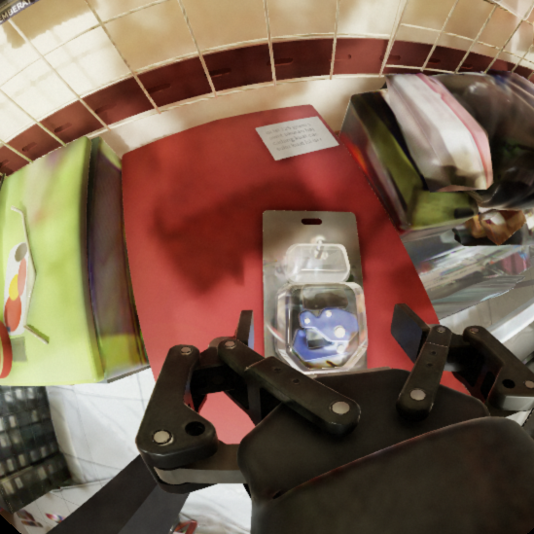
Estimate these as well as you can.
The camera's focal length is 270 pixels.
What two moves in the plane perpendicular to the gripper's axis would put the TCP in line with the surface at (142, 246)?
143mm left, 33mm up.
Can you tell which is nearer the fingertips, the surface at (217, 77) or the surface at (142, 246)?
The surface at (142, 246).
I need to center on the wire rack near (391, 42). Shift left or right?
Right.
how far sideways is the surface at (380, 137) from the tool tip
69mm right.
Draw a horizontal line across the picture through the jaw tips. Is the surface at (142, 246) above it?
Yes.
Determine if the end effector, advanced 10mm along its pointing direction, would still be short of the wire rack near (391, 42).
Yes.
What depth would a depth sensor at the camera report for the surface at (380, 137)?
224mm.
